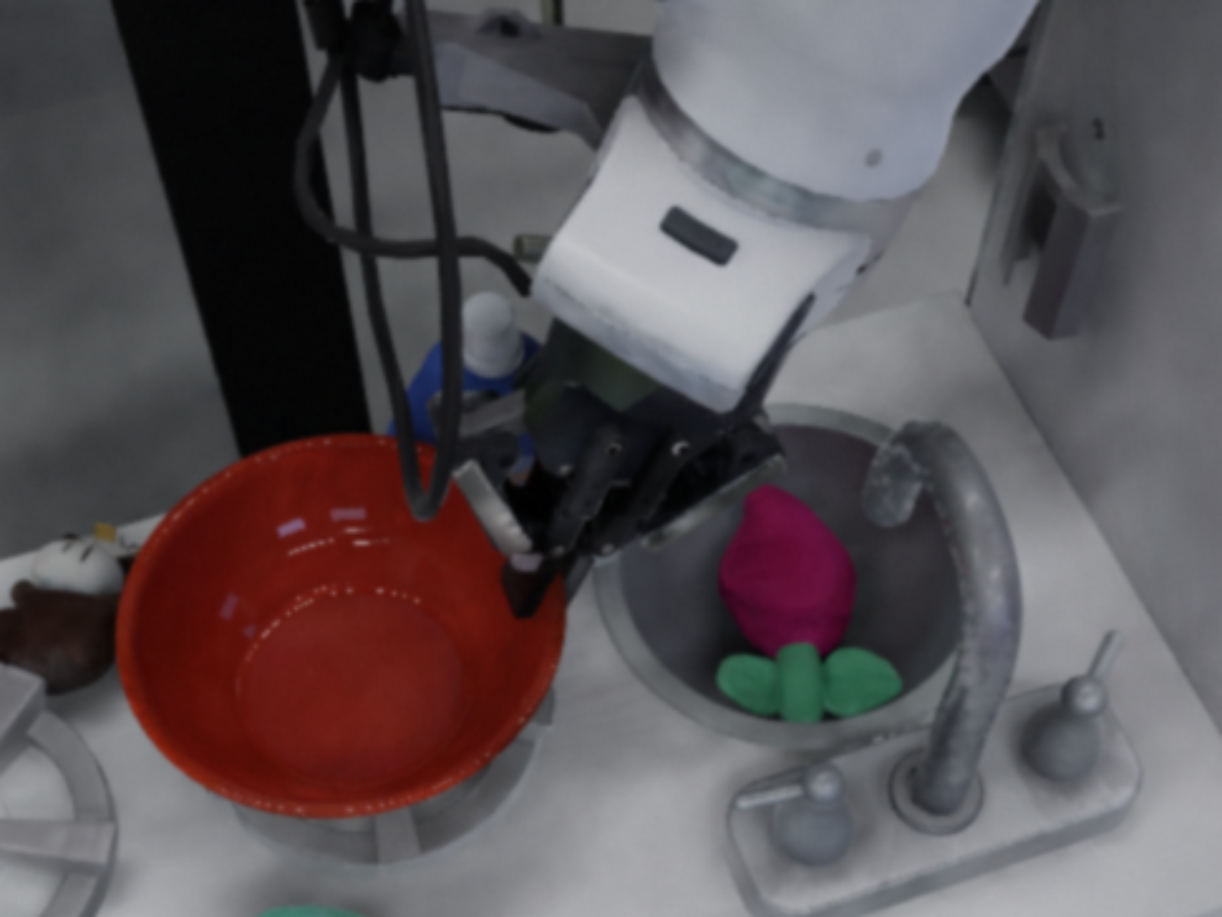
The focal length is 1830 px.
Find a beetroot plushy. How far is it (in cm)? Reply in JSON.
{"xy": [782, 578], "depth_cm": 77.0}
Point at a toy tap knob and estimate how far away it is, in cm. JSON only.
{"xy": [817, 822], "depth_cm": 64.2}
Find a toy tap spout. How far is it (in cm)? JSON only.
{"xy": [915, 457], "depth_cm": 59.1}
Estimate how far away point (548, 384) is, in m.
0.572
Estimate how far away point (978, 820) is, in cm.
67.3
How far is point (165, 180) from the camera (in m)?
0.888
